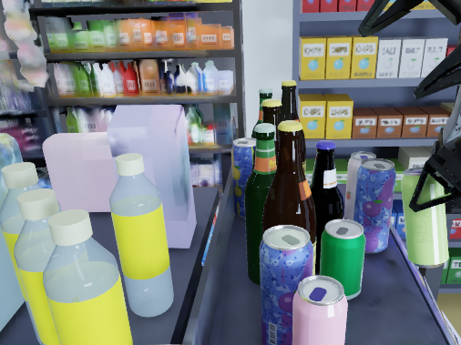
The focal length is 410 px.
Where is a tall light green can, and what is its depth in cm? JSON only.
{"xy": [428, 245], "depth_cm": 59.6}
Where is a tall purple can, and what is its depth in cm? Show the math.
Pixel: (371, 192)
Opposite edges: (367, 253), (378, 158)
Size in pixels = sqrt((378 - 367)^2 + (253 - 158)^2) = 96 px
Real size: about 17.3 cm
Distance from the camera = focal length * real size / size in pixels = 410 * 17.3 / 96 = 73.9 cm
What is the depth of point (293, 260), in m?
0.469
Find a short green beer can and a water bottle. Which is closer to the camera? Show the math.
Short green beer can: pixel (349, 267), depth: about 60.4 cm
Water bottle: pixel (143, 228), depth: about 54.7 cm
Comparison: 54.7 < 60.4
Closer: water bottle
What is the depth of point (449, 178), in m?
0.531
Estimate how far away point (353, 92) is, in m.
2.342
